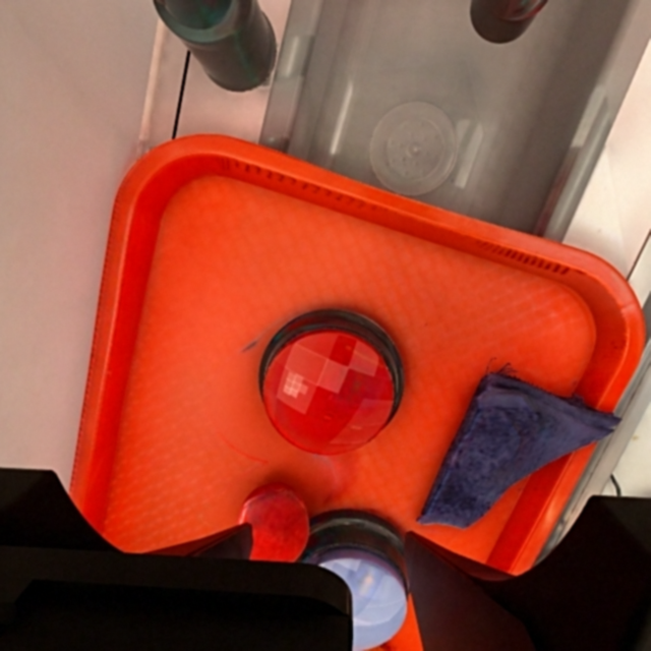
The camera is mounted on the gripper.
The dark blue cloth at (512,422) has a depth from the camera of 19.9 centimeters.
The extra depth of point (138,434) over the red button at (320,361) is 5.5 centimeters.
In the depth comparison of point (289,398) and point (376,450), the closer one is point (289,398).
The distance from the camera to point (464,237) is 18.7 centimeters.
By my estimate, point (274,483) is 22.0 centimeters from the camera.
Point (401,647) is at a depth of 25.9 centimeters.
The photo places point (430,485) at a depth of 23.0 centimeters.
